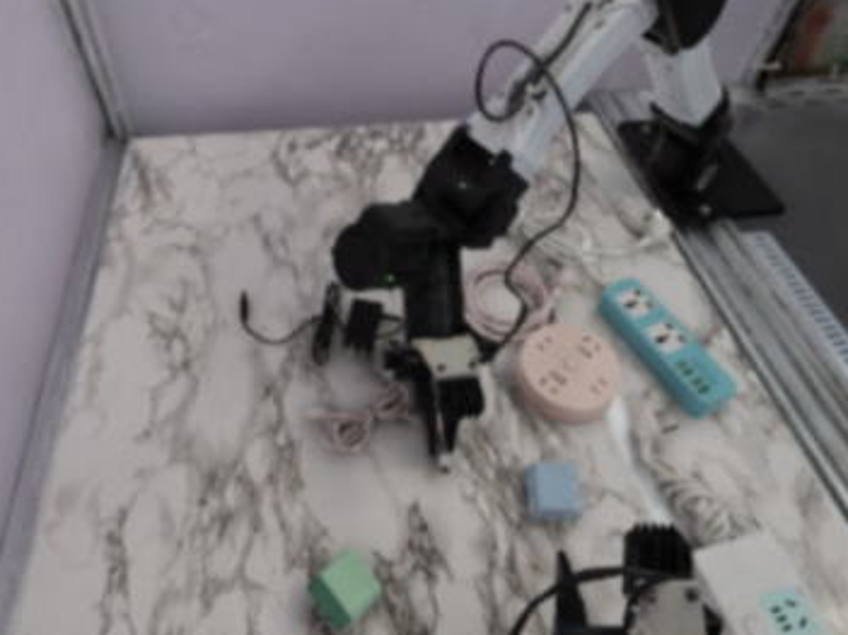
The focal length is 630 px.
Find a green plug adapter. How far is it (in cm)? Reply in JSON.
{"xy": [361, 590], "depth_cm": 48.8}
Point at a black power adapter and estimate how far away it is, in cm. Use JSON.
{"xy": [353, 336], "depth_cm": 65.1}
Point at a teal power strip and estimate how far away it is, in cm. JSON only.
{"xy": [675, 344], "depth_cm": 65.8}
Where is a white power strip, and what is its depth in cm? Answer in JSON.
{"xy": [764, 616], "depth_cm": 48.5}
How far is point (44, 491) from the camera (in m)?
0.562
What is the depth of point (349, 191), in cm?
84.3
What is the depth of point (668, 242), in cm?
80.5
